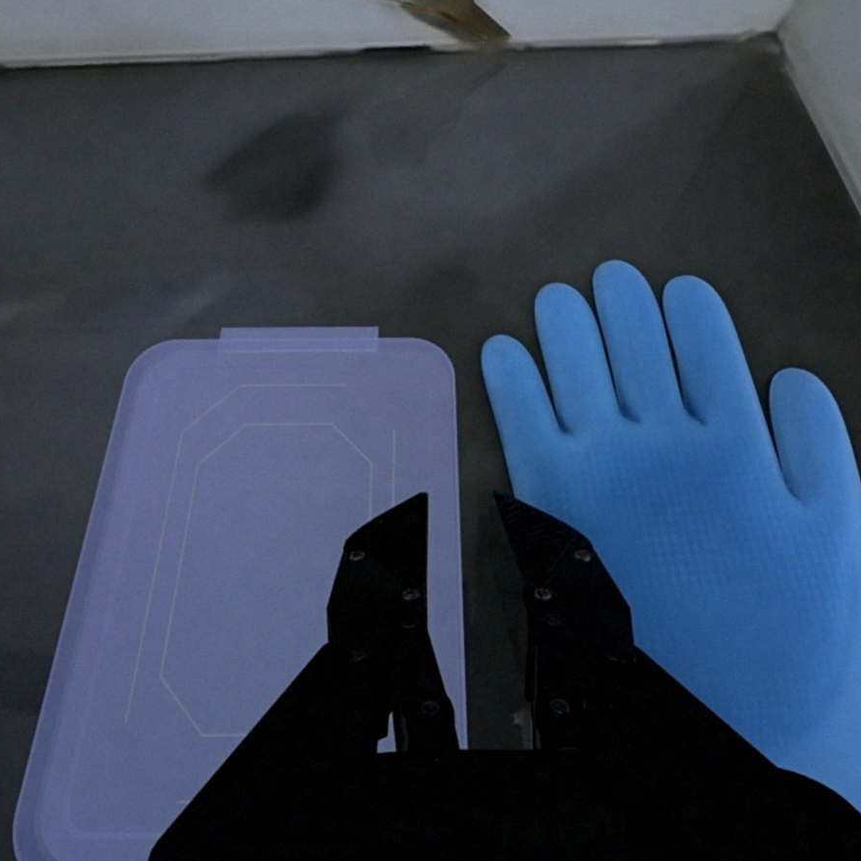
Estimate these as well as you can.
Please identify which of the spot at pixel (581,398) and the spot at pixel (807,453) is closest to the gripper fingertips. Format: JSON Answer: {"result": "spot at pixel (581,398)"}
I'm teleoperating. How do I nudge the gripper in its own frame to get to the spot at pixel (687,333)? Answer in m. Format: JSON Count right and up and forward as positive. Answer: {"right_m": 0.110, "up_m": 0.068, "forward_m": 0.058}
